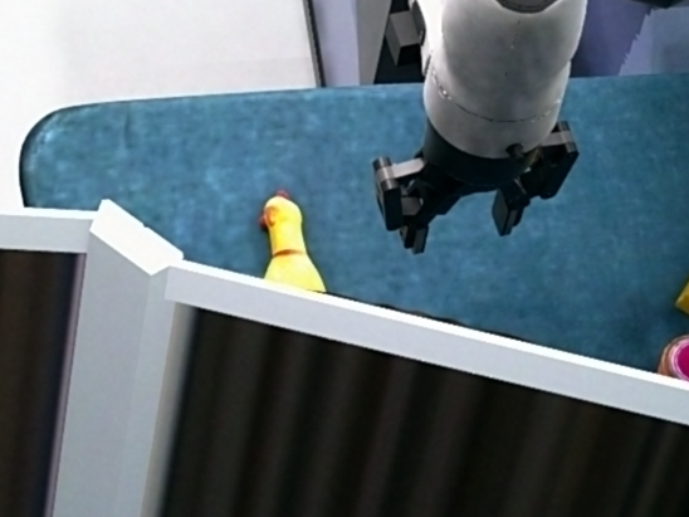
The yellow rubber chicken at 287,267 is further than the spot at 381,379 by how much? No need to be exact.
1.1 meters
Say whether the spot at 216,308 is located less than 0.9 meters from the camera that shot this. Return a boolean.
false
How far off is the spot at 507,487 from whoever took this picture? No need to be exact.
2.3 meters
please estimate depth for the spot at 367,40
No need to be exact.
3.7 meters
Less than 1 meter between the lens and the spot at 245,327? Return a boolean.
false
